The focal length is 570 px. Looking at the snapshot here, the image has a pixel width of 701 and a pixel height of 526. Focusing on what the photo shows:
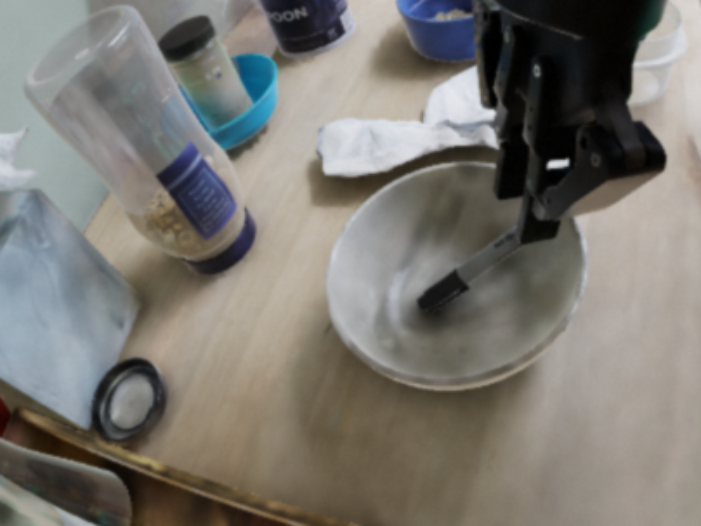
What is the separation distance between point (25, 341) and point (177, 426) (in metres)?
0.114

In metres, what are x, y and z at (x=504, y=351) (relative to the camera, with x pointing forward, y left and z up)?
(0.300, -0.084, -0.048)

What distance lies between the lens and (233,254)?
0.408 m

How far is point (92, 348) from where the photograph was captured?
37.6 centimetres

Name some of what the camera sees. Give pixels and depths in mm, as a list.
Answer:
- grey marker (509, 245): 300 mm

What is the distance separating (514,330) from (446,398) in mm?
54

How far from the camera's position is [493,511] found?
263 millimetres

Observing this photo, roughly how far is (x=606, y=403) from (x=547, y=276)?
0.080 metres

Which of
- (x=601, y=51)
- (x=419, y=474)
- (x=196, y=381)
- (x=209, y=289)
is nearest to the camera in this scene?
(x=601, y=51)

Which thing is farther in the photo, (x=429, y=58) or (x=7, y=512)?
(x=429, y=58)

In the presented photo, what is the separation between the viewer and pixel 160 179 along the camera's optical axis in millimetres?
333

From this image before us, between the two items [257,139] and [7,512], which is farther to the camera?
[257,139]

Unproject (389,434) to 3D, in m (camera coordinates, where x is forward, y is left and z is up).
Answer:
(0.306, -0.021, -0.095)

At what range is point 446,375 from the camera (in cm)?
29.5

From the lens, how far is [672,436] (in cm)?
25.4

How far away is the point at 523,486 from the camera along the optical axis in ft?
0.872

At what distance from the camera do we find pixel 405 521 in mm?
274

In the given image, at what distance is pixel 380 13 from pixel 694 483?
0.529m
